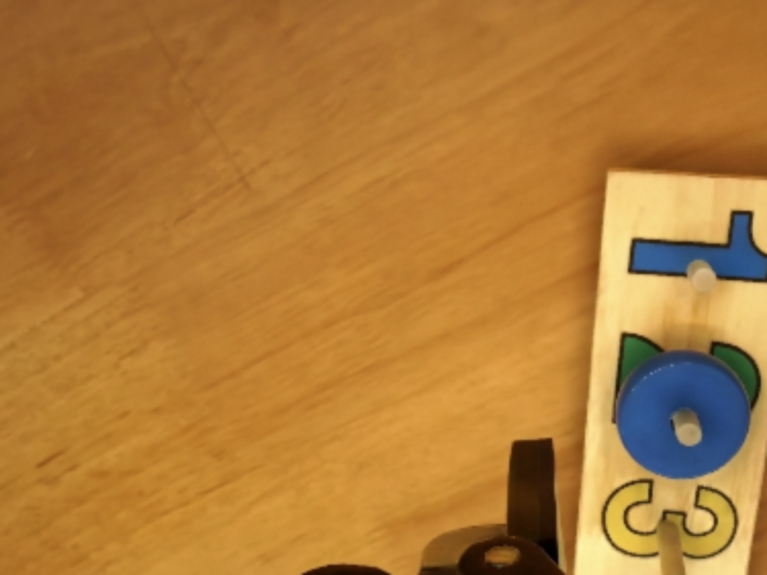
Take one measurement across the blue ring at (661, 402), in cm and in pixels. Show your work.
True size ≈ 3.8 cm
Edge pixels: (616, 414), (750, 414)
Size in the image = 750 − 616 = 134 px
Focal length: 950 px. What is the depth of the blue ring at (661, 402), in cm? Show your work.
Distance = focal length × true size ÷ size in the image = 950 × 3.8 ÷ 134 = 26.9 cm
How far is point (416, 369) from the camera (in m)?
0.293
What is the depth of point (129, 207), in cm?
28.0
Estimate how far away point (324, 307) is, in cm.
28.7
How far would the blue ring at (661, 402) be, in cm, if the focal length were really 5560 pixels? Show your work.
Distance = focal length × true size ÷ size in the image = 5560 × 3.8 ÷ 134 = 157.7 cm
